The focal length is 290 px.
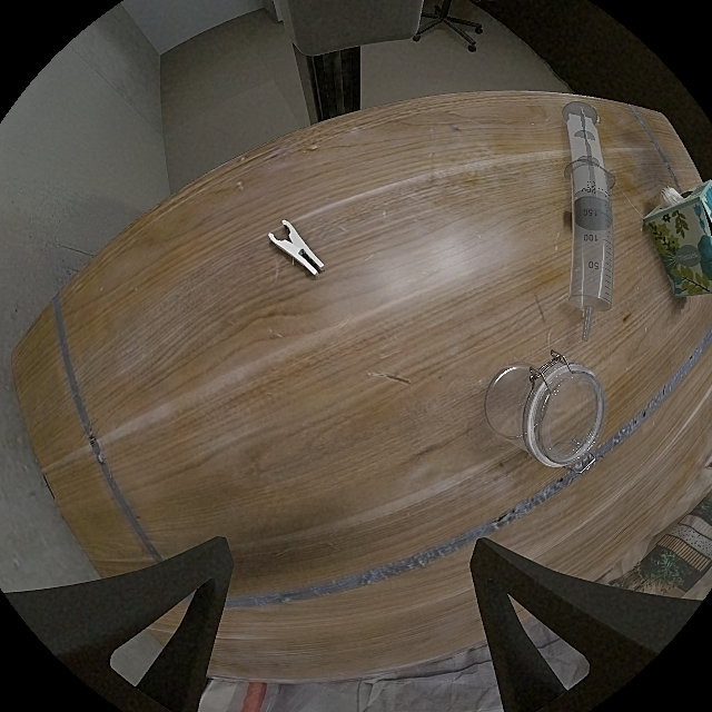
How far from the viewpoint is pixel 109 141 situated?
620 millimetres

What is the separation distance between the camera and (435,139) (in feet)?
0.79

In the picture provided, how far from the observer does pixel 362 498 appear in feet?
0.84

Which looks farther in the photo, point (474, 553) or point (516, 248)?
point (516, 248)

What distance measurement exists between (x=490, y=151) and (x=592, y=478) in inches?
15.74

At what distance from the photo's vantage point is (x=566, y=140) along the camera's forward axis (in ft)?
0.78

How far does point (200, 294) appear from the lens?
0.822 feet

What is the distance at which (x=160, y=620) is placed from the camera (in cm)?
27.2

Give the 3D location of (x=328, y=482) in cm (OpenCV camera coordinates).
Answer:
(-2.5, 11.8, 25.6)

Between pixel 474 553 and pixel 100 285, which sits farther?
pixel 100 285

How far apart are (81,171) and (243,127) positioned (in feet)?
2.87

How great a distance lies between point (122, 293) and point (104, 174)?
2.956ft

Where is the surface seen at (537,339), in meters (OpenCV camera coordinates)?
(0.178, -0.016, 0.249)

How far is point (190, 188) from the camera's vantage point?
24.6 centimetres

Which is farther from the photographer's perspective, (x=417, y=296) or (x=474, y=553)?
(x=417, y=296)

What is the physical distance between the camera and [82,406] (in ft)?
0.84

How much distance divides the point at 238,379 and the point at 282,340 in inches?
2.17
